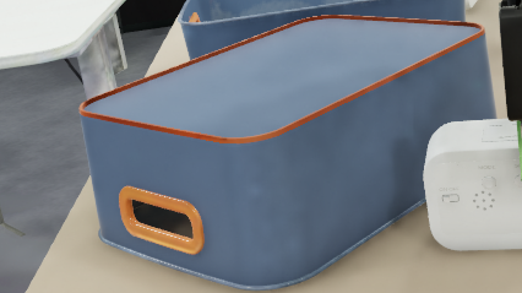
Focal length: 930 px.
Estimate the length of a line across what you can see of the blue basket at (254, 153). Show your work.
Actual size ≈ 29.6 cm
Edge pixels: (99, 225), (491, 79)
Size in the image = sqrt((491 - 99)^2 + (225 - 79)^2) = 418 px
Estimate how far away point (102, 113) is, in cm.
61.9
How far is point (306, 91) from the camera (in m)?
0.605
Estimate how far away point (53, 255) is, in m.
0.635
